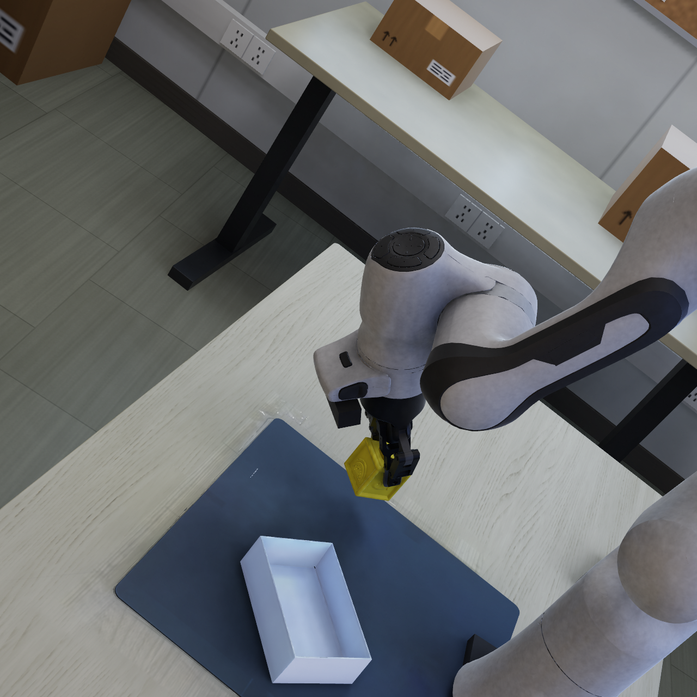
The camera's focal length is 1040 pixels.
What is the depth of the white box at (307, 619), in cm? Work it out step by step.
Real size: about 15.8 cm
Edges: (286, 538), (325, 683)
Size in the image = sqrt((325 - 286)^2 + (683 - 538)^2) = 150 px
Depth = focal length * real size / size in the image = 1040 * 15.8 / 150 = 109.5 cm
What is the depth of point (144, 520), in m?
1.109
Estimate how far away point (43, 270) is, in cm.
253.0
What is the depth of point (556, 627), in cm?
106.0
